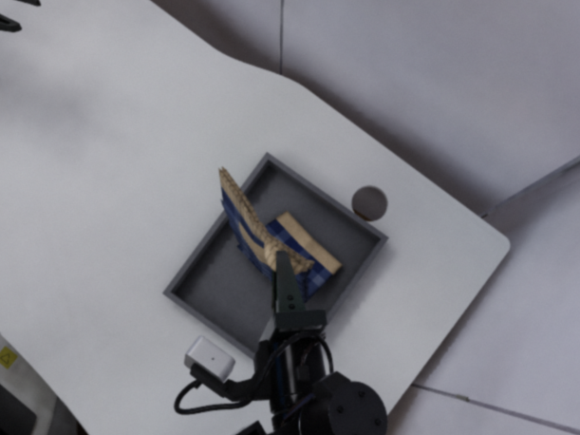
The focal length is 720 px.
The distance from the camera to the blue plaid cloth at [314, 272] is 39.5 inches.
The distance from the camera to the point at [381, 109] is 41.4 inches.
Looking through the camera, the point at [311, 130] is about 41.9 inches away.
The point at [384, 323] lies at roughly 40.3 inches from the camera.
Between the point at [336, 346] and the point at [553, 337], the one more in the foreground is the point at [553, 337].
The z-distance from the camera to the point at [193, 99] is 42.1 inches.
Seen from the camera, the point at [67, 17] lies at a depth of 42.8 inches.
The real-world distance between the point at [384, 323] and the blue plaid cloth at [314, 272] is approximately 5.0 inches.
